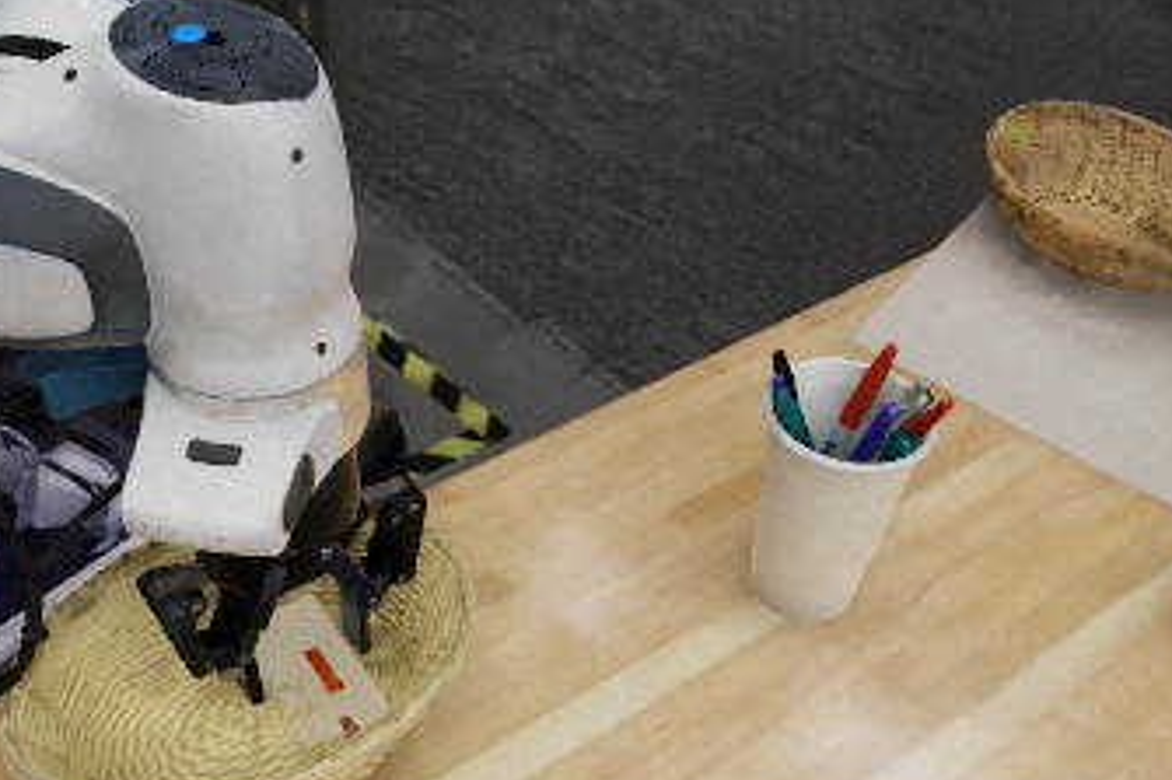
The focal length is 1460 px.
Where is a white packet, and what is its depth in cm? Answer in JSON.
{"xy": [313, 676], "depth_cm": 75.7}
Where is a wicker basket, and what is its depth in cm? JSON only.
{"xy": [1082, 145], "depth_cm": 118.9}
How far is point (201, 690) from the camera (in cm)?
75.1
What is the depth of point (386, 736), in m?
0.672
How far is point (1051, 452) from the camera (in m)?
0.963
